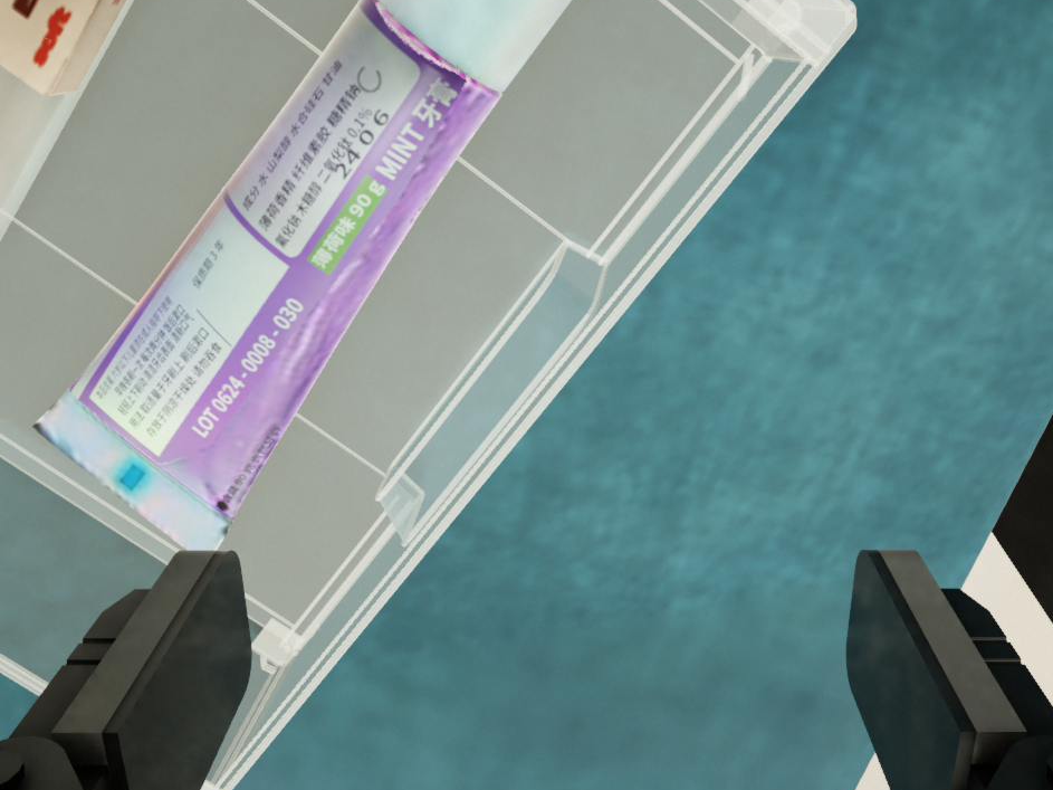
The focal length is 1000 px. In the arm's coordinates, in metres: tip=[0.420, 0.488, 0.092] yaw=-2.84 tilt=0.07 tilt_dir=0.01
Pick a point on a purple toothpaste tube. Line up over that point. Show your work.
Purple toothpaste tube: pixel (275, 236)
Where the gripper would land: (586, 349)
Gap right in the image ≈ -0.060 m
Gap up in the image ≈ 0.035 m
Image right, in the arm's axes = (cos(yaw), sin(yaw)) = (cos(-2.84), sin(-2.84)) = (-0.955, -0.297)
Image up, in the arm's axes = (-sin(yaw), cos(yaw)) = (0.297, -0.955)
Move = gap right · image right + gap up · image up = -0.060 · (-0.955, -0.297) + 0.035 · (0.297, -0.955) = (0.068, -0.016) m
New position = tip + move = (0.420, 0.488) + (0.068, -0.016) = (0.488, 0.472) m
Length of the move = √(0.068² + (-0.016)²) = 0.070 m
Lined up already (within 0.02 m)? 0.070 ≥ 0.02, so no
